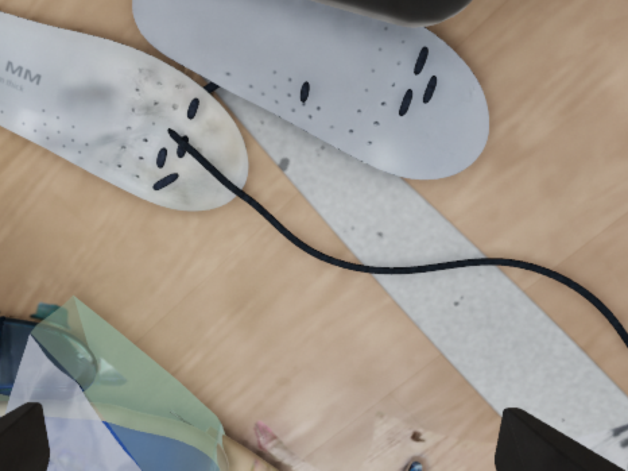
Describe the move, relative to the hand, that would put the fingertips at the grey insole at 34,77. Measure in centimeters. Reply in plain English.
Answer:
The fingertips need to go 14.4 centimeters to the left, 3.2 centimeters up and 25.2 centimeters forward.
What distance separates the black shoelace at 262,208 from the camera (centimeters)? Reply in plain English.
Answer:
The black shoelace sits about 35.0 centimeters away.
Quick one: fingertip distance to the point at 532,157 (centimeters)? Reply in plain English.
Answer:
About 28.1 centimeters.
What's the distance to the point at 414,336 from the camera position (centimeters)? Reply in plain English.
Answer:
Close to 36.4 centimeters.
From the jaws, how far left or right is the black shoelace (centimeters)? Reply in plain English.
Answer:
0.5 centimeters to the left.
